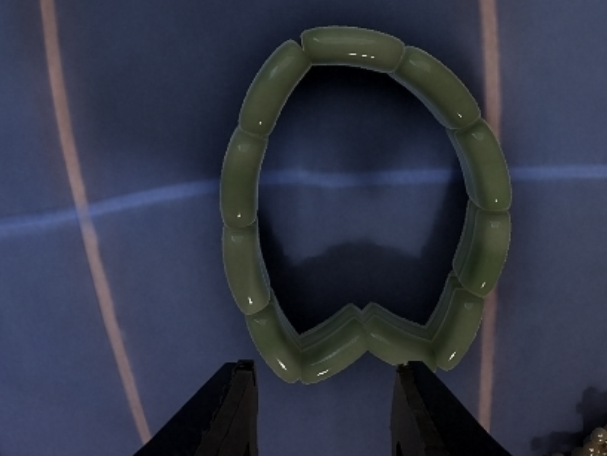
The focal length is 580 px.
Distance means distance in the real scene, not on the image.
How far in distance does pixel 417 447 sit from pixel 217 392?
3.1 centimetres

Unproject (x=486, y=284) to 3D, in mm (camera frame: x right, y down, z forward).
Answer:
(36, 11, 110)

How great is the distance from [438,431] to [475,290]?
0.049 m

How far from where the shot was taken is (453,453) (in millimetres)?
60

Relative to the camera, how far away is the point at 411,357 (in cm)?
11.6

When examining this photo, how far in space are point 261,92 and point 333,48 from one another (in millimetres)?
14

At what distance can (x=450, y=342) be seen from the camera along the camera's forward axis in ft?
0.374

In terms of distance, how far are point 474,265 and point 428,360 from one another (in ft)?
0.073

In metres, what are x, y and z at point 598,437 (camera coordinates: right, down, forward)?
(0.078, 0.055, 0.132)

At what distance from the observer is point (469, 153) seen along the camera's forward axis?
0.104m

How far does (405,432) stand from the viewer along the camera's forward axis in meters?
0.077

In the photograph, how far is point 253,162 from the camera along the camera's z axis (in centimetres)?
10.3

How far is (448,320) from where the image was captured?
11.6 centimetres

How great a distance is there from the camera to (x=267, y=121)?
0.332ft

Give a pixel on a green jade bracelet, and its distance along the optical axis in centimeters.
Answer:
[269,318], 11.4 centimeters
